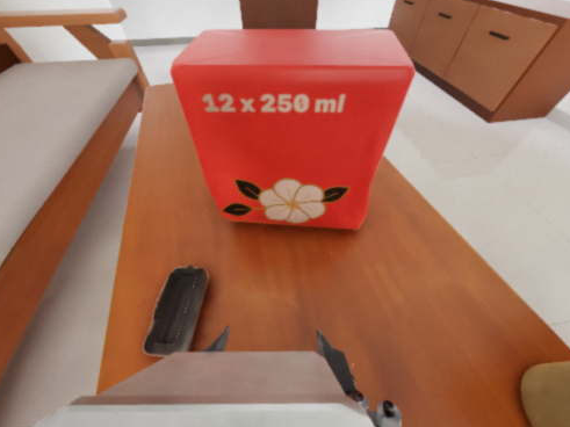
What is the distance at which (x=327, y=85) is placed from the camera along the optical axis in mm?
202

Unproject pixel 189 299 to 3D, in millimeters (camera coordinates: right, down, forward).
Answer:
(-126, 113, 291)

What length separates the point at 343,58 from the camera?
204 millimetres

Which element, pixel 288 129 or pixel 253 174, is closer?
pixel 288 129

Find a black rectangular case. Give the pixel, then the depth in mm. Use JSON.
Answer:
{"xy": [175, 298], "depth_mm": 296}

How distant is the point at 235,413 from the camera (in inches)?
1.02

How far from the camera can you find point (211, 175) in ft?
0.954

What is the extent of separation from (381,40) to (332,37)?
53 millimetres

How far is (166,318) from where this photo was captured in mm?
281

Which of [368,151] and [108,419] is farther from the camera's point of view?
[368,151]

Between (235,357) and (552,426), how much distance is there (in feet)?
1.188

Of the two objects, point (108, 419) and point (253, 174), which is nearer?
point (108, 419)

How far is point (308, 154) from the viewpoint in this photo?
0.261 m

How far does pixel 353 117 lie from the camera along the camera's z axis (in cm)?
22.6

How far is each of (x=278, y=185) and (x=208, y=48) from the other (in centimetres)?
16.5

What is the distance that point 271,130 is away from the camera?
0.785 feet

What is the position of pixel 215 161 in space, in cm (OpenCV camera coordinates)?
(-8.6, -6.6, 27.3)

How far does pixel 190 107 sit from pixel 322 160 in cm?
15.4
